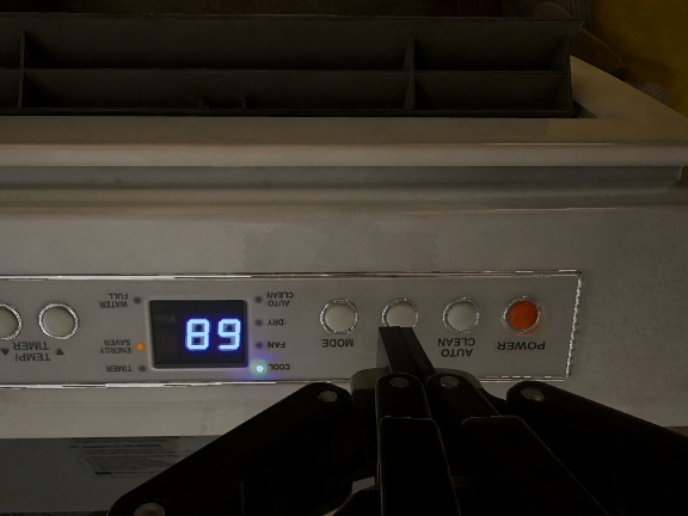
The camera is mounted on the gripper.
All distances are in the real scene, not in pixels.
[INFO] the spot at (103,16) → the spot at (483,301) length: 0.22 m
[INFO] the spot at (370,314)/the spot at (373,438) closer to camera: the spot at (373,438)
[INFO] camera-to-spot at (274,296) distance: 0.20 m
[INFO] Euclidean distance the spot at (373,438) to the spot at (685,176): 0.20 m
